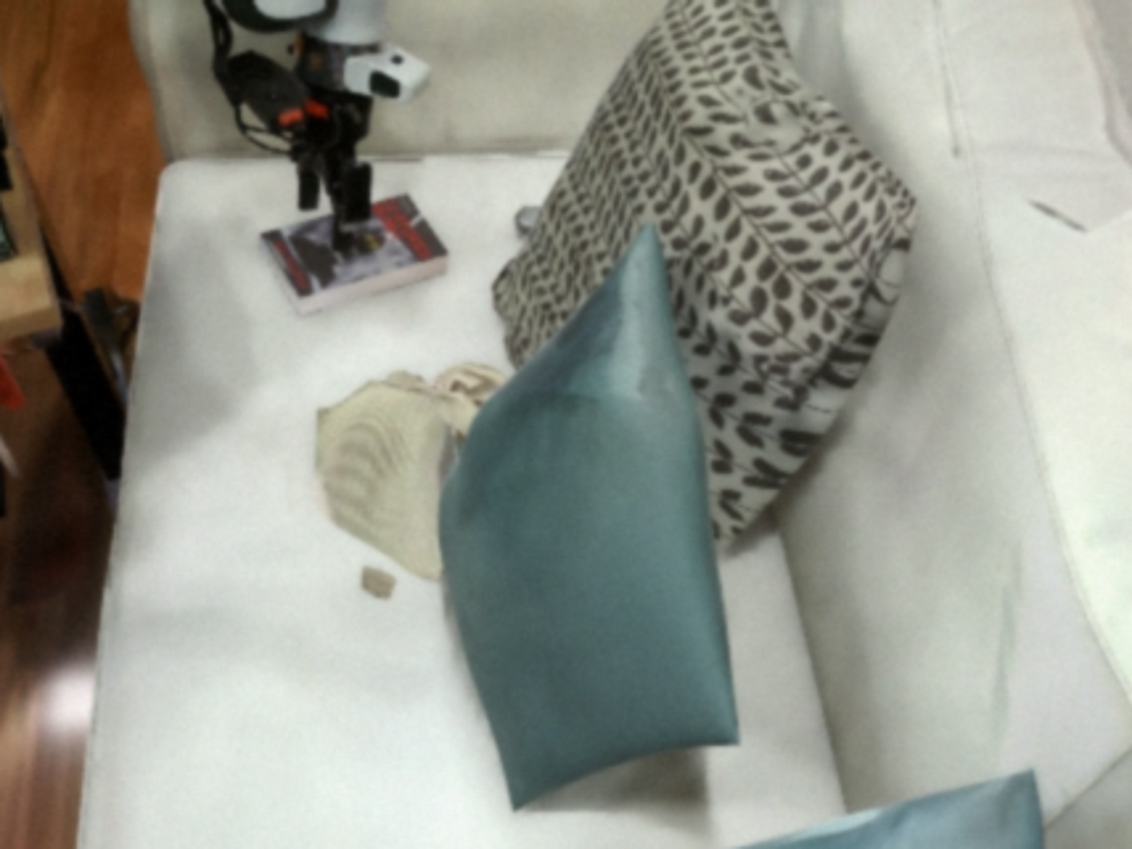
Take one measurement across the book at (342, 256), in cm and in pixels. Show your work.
Actual span ≈ 17.7 cm
Endpoints: (275, 276), (433, 231)
Span in pixels = sqrt((433 - 275)^2 + (276 - 231)^2) = 164 px
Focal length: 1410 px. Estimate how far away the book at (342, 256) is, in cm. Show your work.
Distance from the camera = focal length * actual span / span in pixels = 1410 * 17.7 / 164 = 152.2 cm
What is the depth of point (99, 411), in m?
1.689
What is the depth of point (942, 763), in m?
1.087
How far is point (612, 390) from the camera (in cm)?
106.4
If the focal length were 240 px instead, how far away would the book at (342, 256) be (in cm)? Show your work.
Distance from the camera = focal length * actual span / span in pixels = 240 * 17.7 / 164 = 25.9 cm
